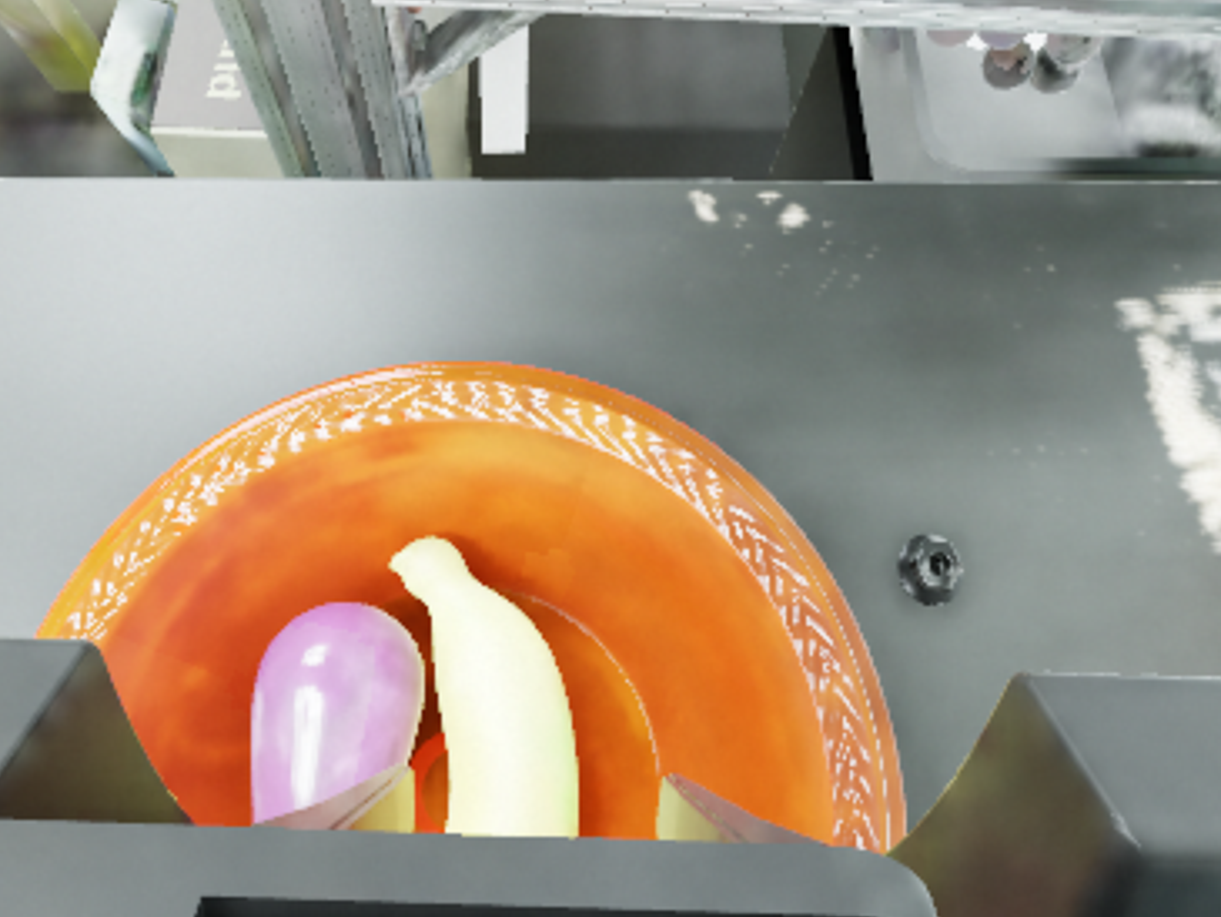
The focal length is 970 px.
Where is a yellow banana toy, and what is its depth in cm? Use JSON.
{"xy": [500, 771], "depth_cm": 20.5}
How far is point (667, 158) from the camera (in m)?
0.992
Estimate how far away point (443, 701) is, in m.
0.217
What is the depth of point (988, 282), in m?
0.286
